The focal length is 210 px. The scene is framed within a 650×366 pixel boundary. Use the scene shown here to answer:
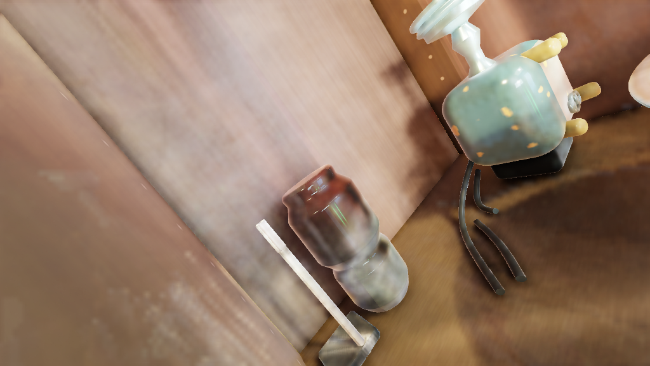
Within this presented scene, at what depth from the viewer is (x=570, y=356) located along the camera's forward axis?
9.0 cm

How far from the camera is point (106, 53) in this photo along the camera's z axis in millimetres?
154

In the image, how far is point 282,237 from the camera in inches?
7.49

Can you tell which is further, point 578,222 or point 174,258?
point 578,222

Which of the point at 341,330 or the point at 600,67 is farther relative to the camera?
the point at 600,67

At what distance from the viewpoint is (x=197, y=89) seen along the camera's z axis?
0.581 feet

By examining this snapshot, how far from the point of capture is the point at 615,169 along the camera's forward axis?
0.149 meters

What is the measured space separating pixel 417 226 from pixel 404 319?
0.108 metres

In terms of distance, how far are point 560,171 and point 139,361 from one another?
0.273m

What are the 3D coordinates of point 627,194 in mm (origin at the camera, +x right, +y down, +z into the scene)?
(188, 7, 130)

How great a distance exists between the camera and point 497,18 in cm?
21.4

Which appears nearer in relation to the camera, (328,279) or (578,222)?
(578,222)

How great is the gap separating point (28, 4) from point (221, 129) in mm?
137

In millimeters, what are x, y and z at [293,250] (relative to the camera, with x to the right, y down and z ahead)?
(-29, 62, 193)

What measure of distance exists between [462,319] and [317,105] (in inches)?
8.45

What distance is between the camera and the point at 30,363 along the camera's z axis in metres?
0.023

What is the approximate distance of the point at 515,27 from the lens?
20.9 centimetres
